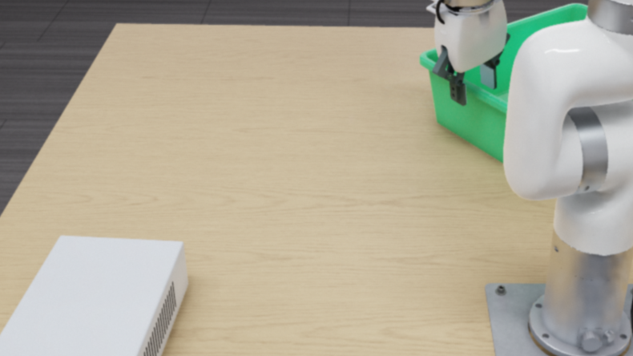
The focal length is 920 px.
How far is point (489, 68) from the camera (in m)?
1.44
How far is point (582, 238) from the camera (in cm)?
102.2
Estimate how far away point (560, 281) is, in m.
1.07
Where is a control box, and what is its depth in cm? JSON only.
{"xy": [94, 313], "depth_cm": 104.5}
